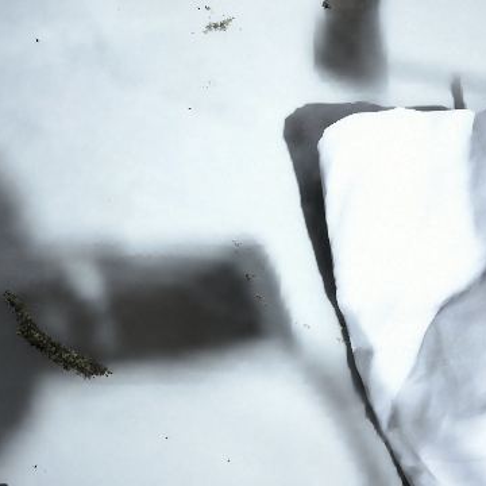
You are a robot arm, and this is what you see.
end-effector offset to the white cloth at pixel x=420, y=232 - Right: 4 cm, up: 0 cm, forward: 9 cm
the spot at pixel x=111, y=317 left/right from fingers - Left: 6 cm
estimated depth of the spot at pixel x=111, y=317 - 18 cm
